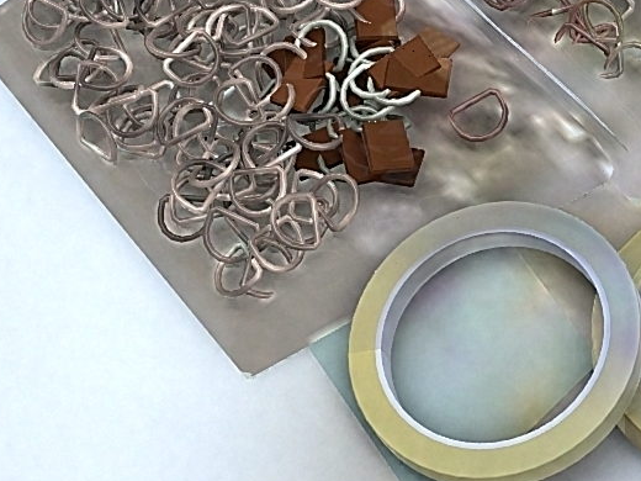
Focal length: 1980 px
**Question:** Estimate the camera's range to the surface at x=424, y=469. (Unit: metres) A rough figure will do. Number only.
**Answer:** 0.64

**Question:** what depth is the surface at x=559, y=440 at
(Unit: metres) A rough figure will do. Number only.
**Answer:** 0.63

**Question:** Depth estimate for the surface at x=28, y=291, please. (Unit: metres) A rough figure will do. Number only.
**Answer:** 0.71

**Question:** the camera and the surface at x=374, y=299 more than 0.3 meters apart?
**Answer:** yes

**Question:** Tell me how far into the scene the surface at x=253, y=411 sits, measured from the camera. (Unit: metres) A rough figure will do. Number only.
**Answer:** 0.68

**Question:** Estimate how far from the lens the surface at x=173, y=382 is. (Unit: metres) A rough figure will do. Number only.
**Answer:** 0.69

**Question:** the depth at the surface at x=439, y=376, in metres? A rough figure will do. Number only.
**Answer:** 0.67

